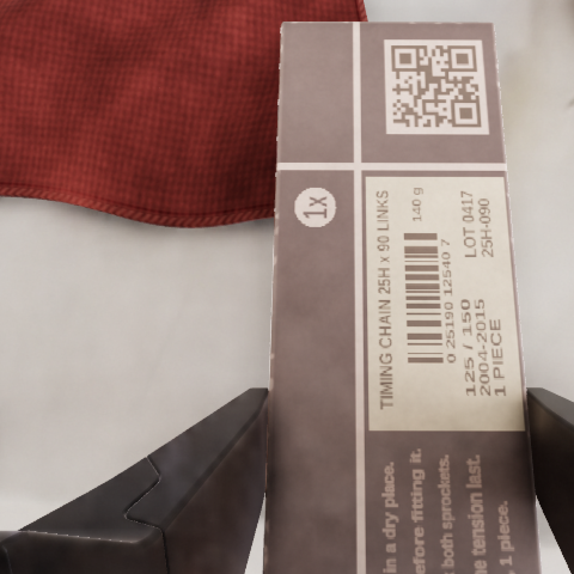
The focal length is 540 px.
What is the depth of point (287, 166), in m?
0.115
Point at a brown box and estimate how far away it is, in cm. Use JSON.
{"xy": [433, 261], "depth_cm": 11.0}
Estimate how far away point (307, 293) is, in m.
0.108
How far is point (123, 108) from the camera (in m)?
0.161
